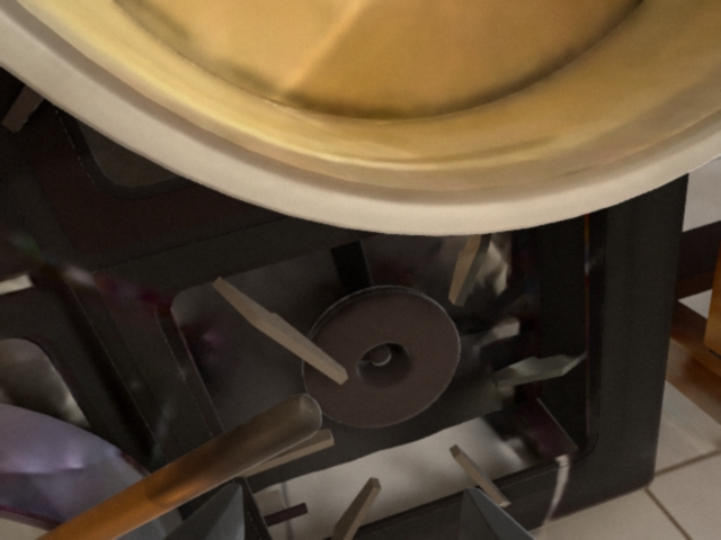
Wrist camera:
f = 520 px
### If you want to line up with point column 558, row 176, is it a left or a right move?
right

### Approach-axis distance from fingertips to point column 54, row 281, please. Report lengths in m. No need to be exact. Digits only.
0.16

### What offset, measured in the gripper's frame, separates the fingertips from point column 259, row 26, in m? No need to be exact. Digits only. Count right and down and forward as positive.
[-0.03, -0.11, +0.12]

